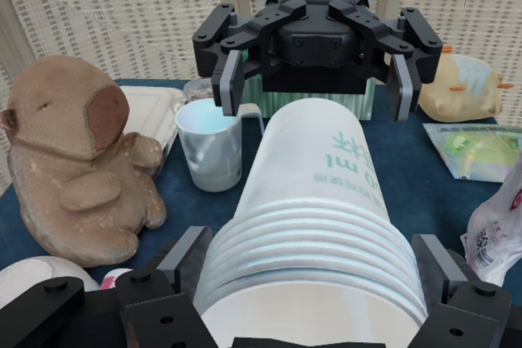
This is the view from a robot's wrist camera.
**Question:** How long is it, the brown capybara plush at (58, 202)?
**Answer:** 0.198 meters.

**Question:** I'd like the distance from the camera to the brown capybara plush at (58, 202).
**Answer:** 0.400 meters.

